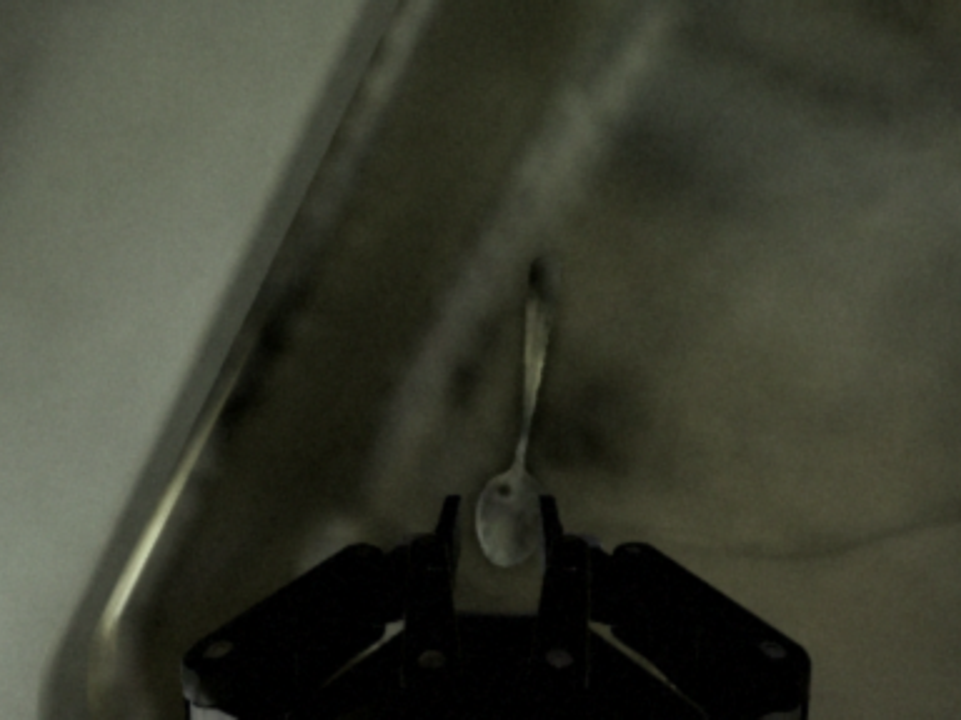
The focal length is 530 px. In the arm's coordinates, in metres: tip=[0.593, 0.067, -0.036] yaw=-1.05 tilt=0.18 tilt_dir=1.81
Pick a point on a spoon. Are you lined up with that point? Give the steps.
Spoon: pixel (499, 536)
Spot straight below the gripper: (518, 478)
Error right in the image ≈ -0.010 m
Error up in the image ≈ -0.031 m
Image right, in the arm's axes = (cos(yaw), sin(yaw)) = (cos(-1.05), sin(-1.05)) = (0.498, -0.867)
Image up, in the arm's axes = (-sin(yaw), cos(yaw)) = (0.867, 0.498)
Move = error right × image right + error up × image up = -0.010 × (0.498, -0.867) + (-0.031) × (0.867, 0.498) = (-0.032, -0.007) m
Goal = tip + move = (0.593, 0.067) + (-0.032, -0.007) = (0.561, 0.060) m
Length of the move = √((-0.032)² + (-0.007)²) = 0.033 m
Lined up (within 0.02 m)? 0.033 ≥ 0.02, so no
